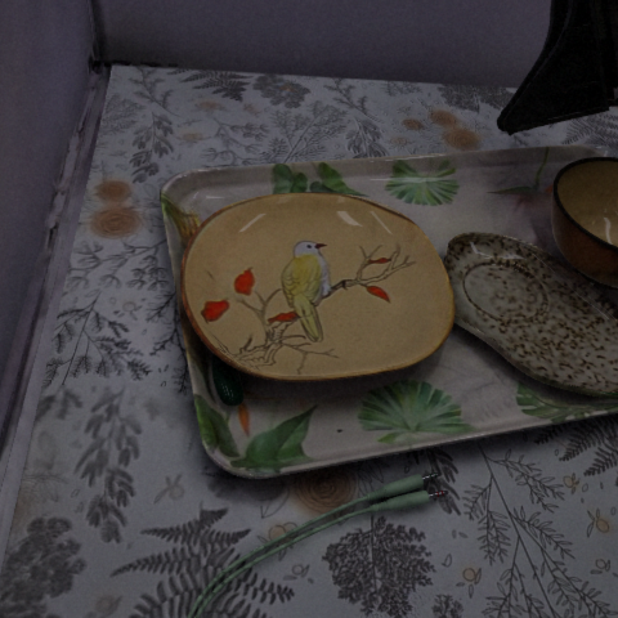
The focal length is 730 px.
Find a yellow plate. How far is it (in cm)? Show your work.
Location: (376, 298)
Edges: (181, 295), (449, 277)
Apparent span = sqrt((449 - 181)^2 + (295 - 277)^2) = 269 px
Physical span ≈ 19.6 cm
Depth = focal length * physical span / apparent span = 730 * 19.6 / 269 = 53.2 cm
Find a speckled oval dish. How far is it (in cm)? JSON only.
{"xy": [528, 321], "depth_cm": 55.8}
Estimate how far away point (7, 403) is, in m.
0.489
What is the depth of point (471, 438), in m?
0.466
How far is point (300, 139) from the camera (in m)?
0.711
